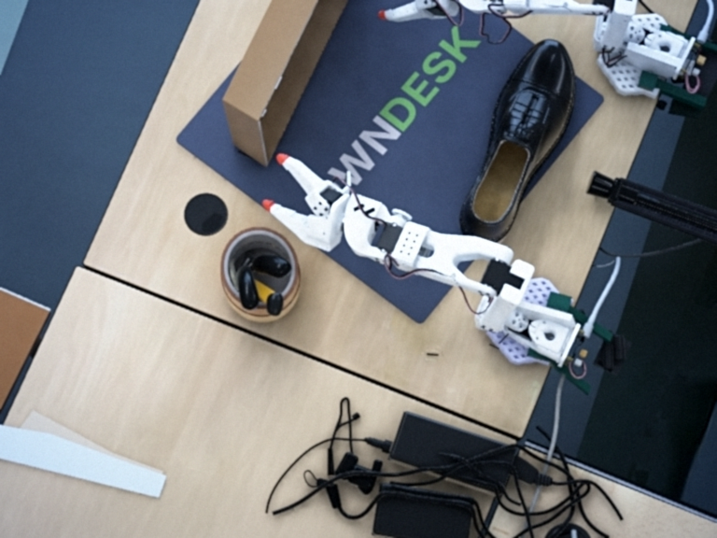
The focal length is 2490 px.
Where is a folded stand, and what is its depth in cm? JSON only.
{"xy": [625, 196], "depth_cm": 309.5}
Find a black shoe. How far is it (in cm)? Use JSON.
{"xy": [526, 129], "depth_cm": 304.6}
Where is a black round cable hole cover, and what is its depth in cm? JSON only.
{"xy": [209, 216], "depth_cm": 311.9}
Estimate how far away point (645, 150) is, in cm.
390.8
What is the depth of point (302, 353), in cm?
309.1
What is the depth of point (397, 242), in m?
2.925
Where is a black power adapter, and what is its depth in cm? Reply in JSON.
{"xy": [422, 438], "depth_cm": 303.0}
